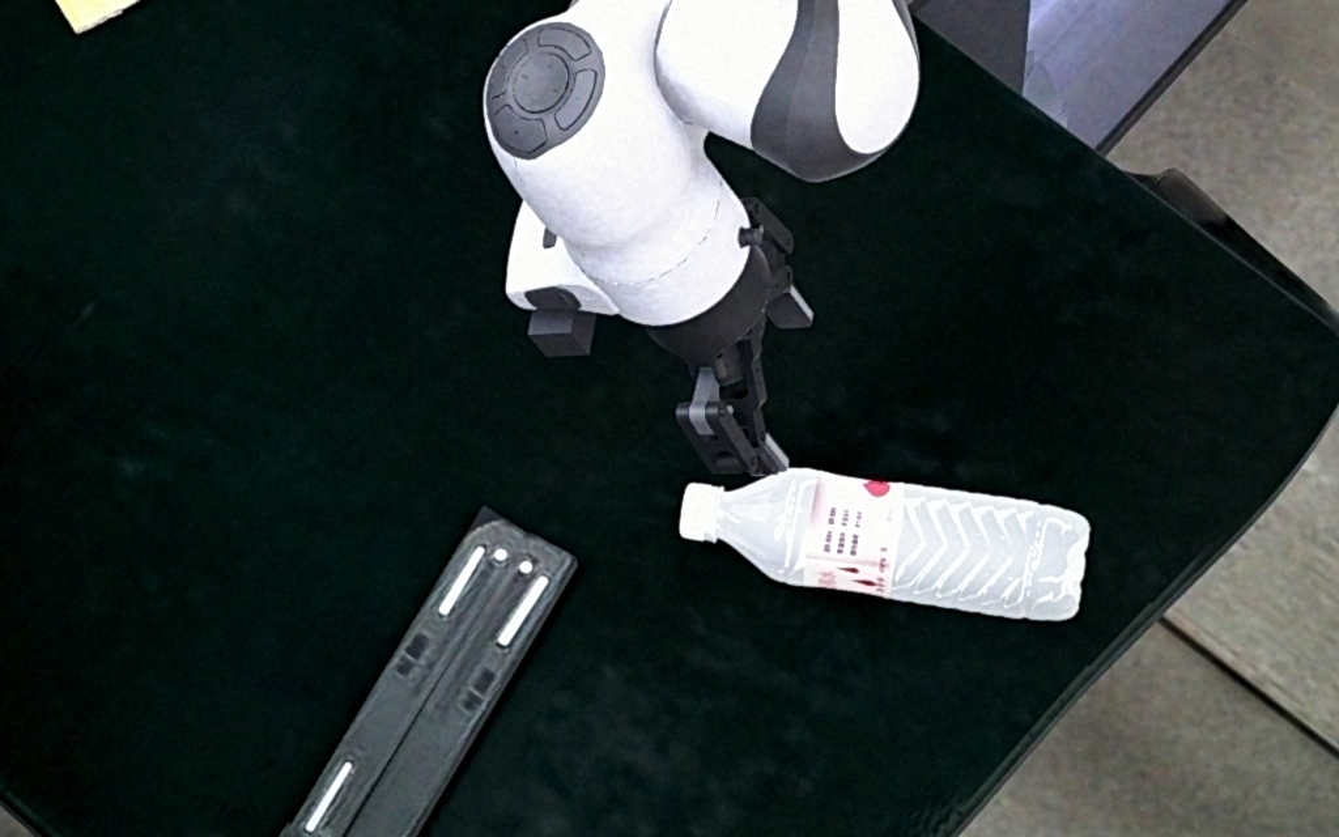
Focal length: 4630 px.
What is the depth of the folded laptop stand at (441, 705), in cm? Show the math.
Real span: about 6.4 cm
Opposite edges: (384, 670), (479, 729)
Span in the image = sqrt((479 - 384)^2 + (729 - 670)^2) = 112 px
Depth = focal length * real span / span in the image = 4630 * 6.4 / 112 = 264.6 cm
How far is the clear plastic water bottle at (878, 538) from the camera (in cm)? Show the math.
Real span: about 21.6 cm
Opposite edges: (705, 513), (1083, 568)
Span in the image = sqrt((1083 - 705)^2 + (568 - 513)^2) = 382 px
Depth = focal length * real span / span in the image = 4630 * 21.6 / 382 = 261.8 cm
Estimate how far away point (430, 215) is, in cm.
275.1
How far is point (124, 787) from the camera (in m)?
2.609
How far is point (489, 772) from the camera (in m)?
2.607
